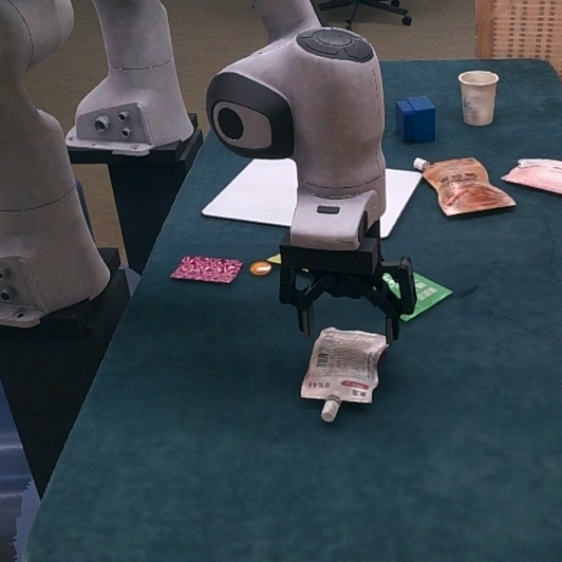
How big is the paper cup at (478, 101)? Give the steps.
Actual size ≈ 10.5 cm
Edge pixels: (478, 71), (478, 125)
Size in the image = 125 − 71 = 54 px
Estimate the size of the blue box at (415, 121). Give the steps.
Actual size ≈ 8.6 cm
Edge pixels: (415, 97), (415, 143)
Size in the image = 143 − 97 = 46 px
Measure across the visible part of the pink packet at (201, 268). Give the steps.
Actual size ≈ 8.5 cm
Edge pixels: (179, 267), (238, 271)
Size in the image = √((238 − 179)² + (271 − 267)²) = 59 px
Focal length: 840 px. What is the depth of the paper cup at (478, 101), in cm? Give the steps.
Depth = focal length × actual size / size in the image = 840 × 10.5 / 54 = 163.3 cm
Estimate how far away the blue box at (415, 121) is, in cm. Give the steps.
Depth = focal length × actual size / size in the image = 840 × 8.6 / 46 = 157.0 cm
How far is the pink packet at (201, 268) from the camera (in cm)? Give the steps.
Depth = focal length × actual size / size in the image = 840 × 8.5 / 59 = 121.0 cm
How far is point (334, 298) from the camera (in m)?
1.099
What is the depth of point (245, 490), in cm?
81.9
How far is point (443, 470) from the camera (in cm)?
83.5
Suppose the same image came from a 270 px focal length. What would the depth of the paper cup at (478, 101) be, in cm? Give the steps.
Depth = focal length × actual size / size in the image = 270 × 10.5 / 54 = 52.5 cm
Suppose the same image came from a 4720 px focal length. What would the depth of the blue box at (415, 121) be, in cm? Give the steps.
Depth = focal length × actual size / size in the image = 4720 × 8.6 / 46 = 882.4 cm
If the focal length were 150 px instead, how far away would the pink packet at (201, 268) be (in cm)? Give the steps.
Depth = focal length × actual size / size in the image = 150 × 8.5 / 59 = 21.6 cm
